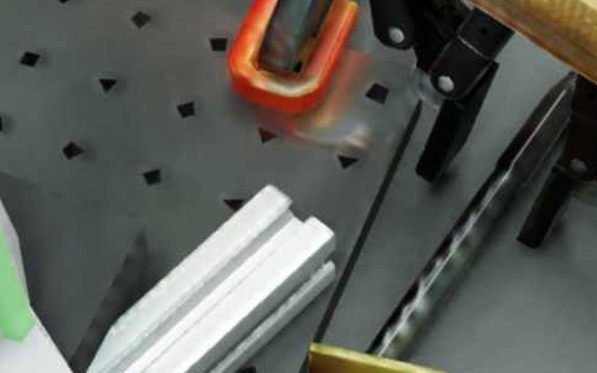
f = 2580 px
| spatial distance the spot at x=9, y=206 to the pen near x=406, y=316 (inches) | 4.6 |
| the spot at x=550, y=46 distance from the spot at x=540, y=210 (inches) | 6.6 |
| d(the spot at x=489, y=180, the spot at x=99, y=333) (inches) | 5.3 |
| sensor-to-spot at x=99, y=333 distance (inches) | 27.0 |
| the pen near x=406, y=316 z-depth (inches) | 28.6 |
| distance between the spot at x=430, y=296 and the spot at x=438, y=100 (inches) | 2.2 |
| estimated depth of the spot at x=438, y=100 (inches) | 28.6 |
